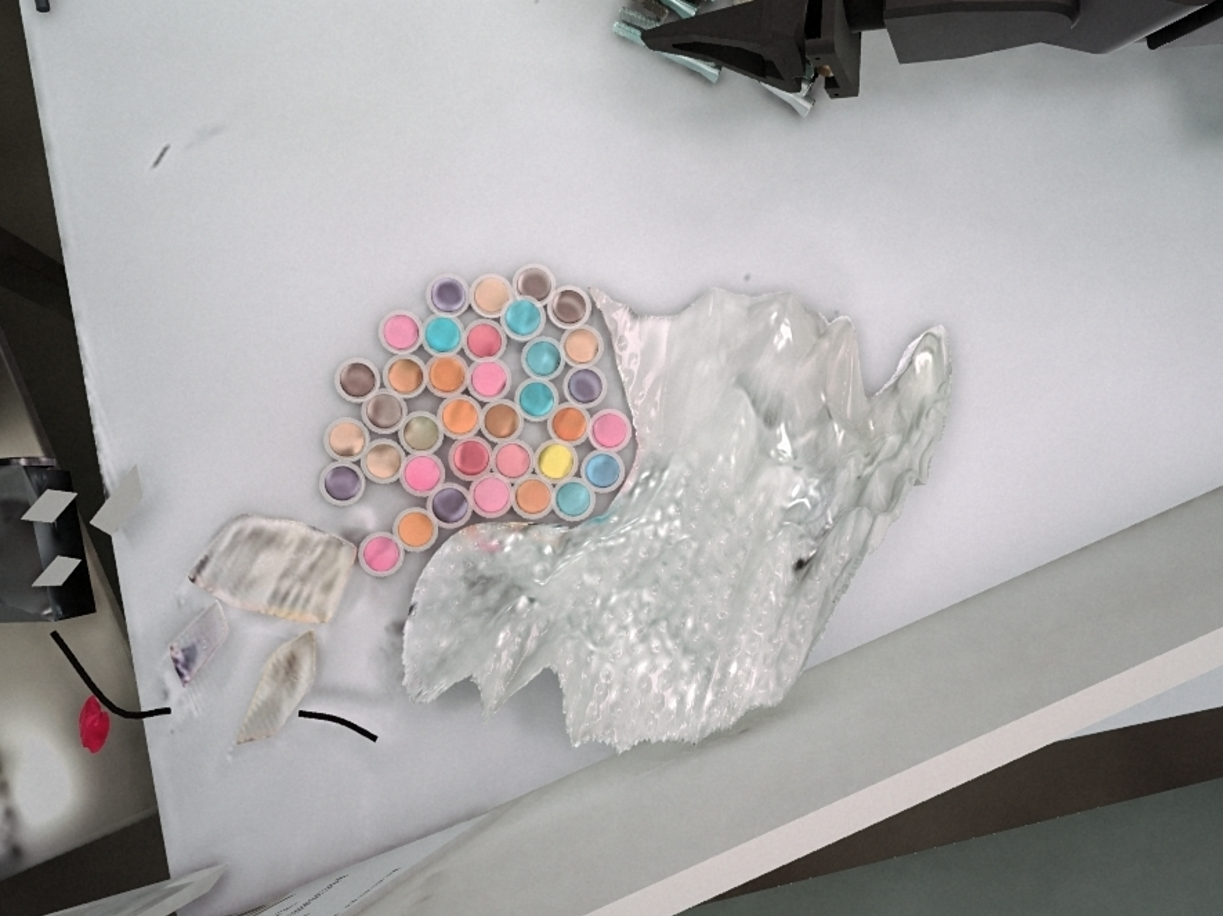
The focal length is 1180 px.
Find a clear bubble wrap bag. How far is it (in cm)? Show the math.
Pixel: (764, 456)
Edge pixels: (565, 715), (804, 304)
Apparent size = sqrt((804 - 565)**2 + (715 - 304)**2) = 475 px
True size ~ 27.4 cm
Depth = focal length * true size / apparent size = 1180 * 27.4 / 475 = 68.1 cm
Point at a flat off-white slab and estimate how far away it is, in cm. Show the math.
Pixel: (300, 580)
Edge pixels: (207, 551), (345, 582)
Apparent size = sqrt((345 - 207)**2 + (582 - 551)**2) = 141 px
True size ~ 7.8 cm
Depth = focal length * true size / apparent size = 1180 * 7.8 / 141 = 65.3 cm
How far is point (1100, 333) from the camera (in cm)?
72.4
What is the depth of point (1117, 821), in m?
1.439
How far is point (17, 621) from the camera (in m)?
0.628
